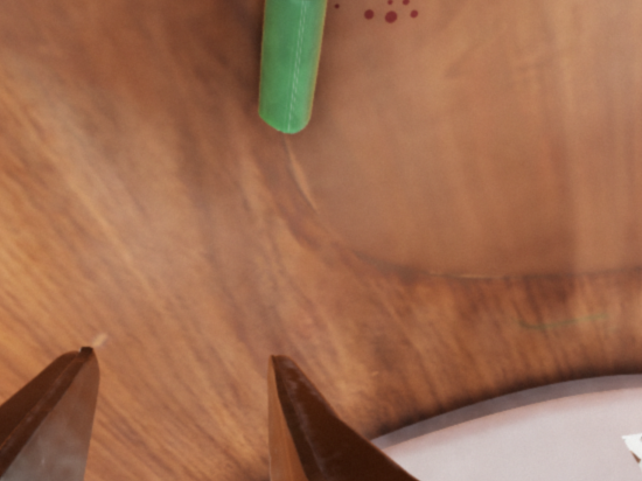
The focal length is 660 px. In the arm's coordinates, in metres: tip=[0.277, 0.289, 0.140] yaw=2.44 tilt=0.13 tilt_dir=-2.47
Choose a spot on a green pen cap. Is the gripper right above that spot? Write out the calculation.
Green pen cap: at (294, 25)
Going straight down, the gripper lands at: (179, 217)
Error right in the picture ≈ 0.025 m
Error up in the picture ≈ 0.059 m
Picture right, in the arm's axes = (cos(yaw), sin(yaw)) = (cos(2.44), sin(2.44)) = (-0.764, 0.645)
Picture up, in the arm's axes = (-sin(yaw), cos(yaw)) = (-0.645, -0.764)
Move = error right × picture right + error up × picture up = 0.025 × (-0.764, 0.645) + 0.059 × (-0.645, -0.764) = (-0.057, -0.029) m
New position = tip + move = (0.277, 0.289) + (-0.057, -0.029) = (0.220, 0.260) m
Distance to move = √((-0.057)² + (-0.029)²) = 0.064 m
Lined up (within 0.02 m)? 0.064 ≥ 0.02, so no
